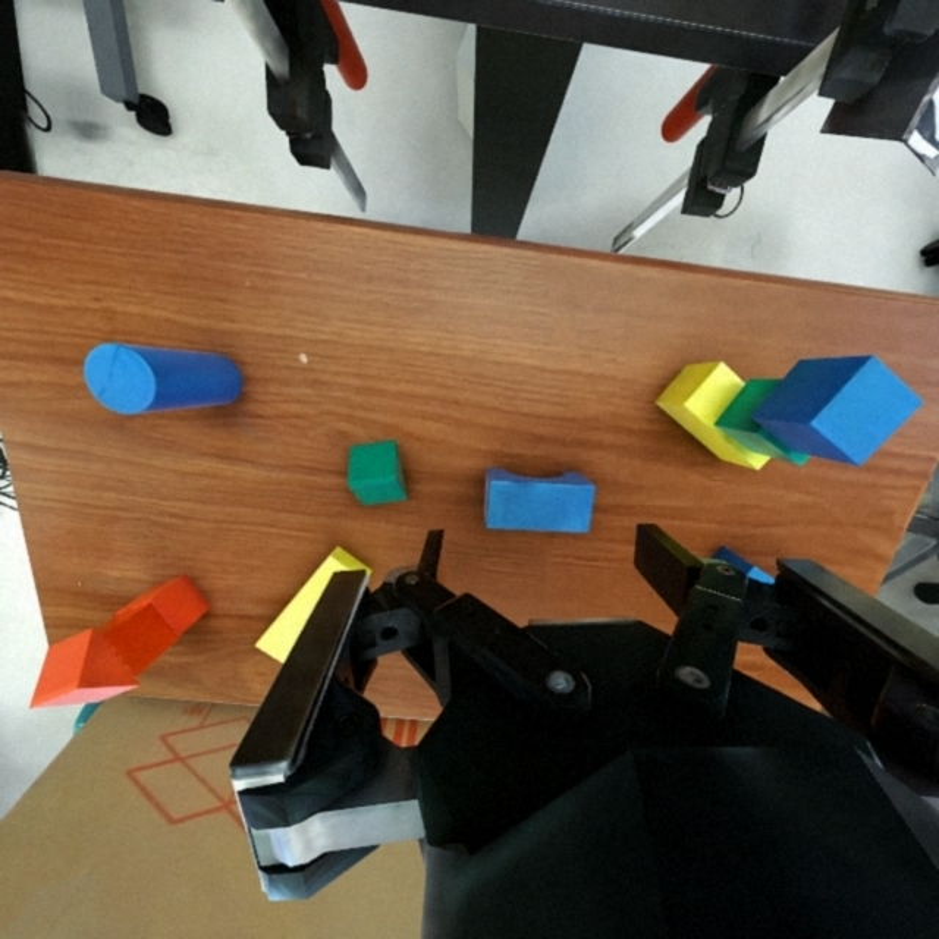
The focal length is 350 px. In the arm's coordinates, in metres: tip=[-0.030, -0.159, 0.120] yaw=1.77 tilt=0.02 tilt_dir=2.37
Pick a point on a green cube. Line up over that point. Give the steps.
Green cube: pixel (769, 445)
Where the gripper would land: (524, 510)
Offset right in the picture ≈ 0.111 m
Offset up in the picture ≈ 0.038 m
Picture right, in the arm's axes = (cos(yaw), sin(yaw)) = (cos(1.77), sin(1.77)) = (-0.198, 0.980)
Picture up, in the arm's axes = (-sin(yaw), cos(yaw)) = (-0.980, -0.198)
Move = offset right × picture right + offset up × picture up = 0.111 × (-0.198, 0.980) + 0.038 × (-0.980, -0.198) = (-0.059, 0.101) m
New position = tip + move = (-0.030, -0.159) + (-0.059, 0.101) = (-0.089, -0.058) m
Length of the move = √((-0.059)² + 0.101²) = 0.117 m
Lined up before moving (within 0.02 m)? 0.117 ≥ 0.02, so no
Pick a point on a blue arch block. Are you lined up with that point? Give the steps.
Blue arch block: pixel (574, 505)
Where the gripper would land: (524, 510)
Offset right in the picture ≈ 0.029 m
Offset up in the picture ≈ 0.001 m
Picture right, in the arm's axes = (cos(yaw), sin(yaw)) = (cos(1.77), sin(1.77)) = (-0.198, 0.980)
Picture up, in the arm's axes = (-sin(yaw), cos(yaw)) = (-0.980, -0.198)
Move = offset right × picture right + offset up × picture up = 0.029 × (-0.198, 0.980) + 0.001 × (-0.980, -0.198) = (-0.007, 0.028) m
New position = tip + move = (-0.030, -0.159) + (-0.007, 0.028) = (-0.037, -0.131) m
Length of the move = √((-0.007)² + 0.028²) = 0.029 m
Lined up (within 0.02 m)? 0.029 ≥ 0.02, so no
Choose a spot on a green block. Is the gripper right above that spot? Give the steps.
Green block: pixel (374, 461)
Where the gripper would land: (524, 510)
Offset right in the picture ≈ -0.087 m
Offset up in the picture ≈ 0.027 m
Picture right, in the arm's axes = (cos(yaw), sin(yaw)) = (cos(1.77), sin(1.77)) = (-0.198, 0.980)
Picture up, in the arm's axes = (-sin(yaw), cos(yaw)) = (-0.980, -0.198)
Move = offset right × picture right + offset up × picture up = -0.087 × (-0.198, 0.980) + 0.027 × (-0.980, -0.198) = (-0.009, -0.091) m
New position = tip + move = (-0.030, -0.159) + (-0.009, -0.091) = (-0.039, -0.250) m
Length of the move = √((-0.009)² + (-0.091)²) = 0.091 m
Lined up (within 0.02 m)? 0.091 ≥ 0.02, so no
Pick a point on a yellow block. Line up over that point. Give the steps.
Yellow block: pixel (688, 401)
Where the gripper would land: (524, 510)
Offset right in the picture ≈ 0.087 m
Offset up in the picture ≈ 0.058 m
Picture right, in the arm's axes = (cos(yaw), sin(yaw)) = (cos(1.77), sin(1.77)) = (-0.198, 0.980)
Picture up, in the arm's axes = (-sin(yaw), cos(yaw)) = (-0.980, -0.198)
Move = offset right × picture right + offset up × picture up = 0.087 × (-0.198, 0.980) + 0.058 × (-0.980, -0.198) = (-0.074, 0.074) m
New position = tip + move = (-0.030, -0.159) + (-0.074, 0.074) = (-0.104, -0.085) m
Length of the move = √((-0.074)² + 0.074²) = 0.105 m
Lined up before moving (within 0.02 m)? 0.105 ≥ 0.02, so no
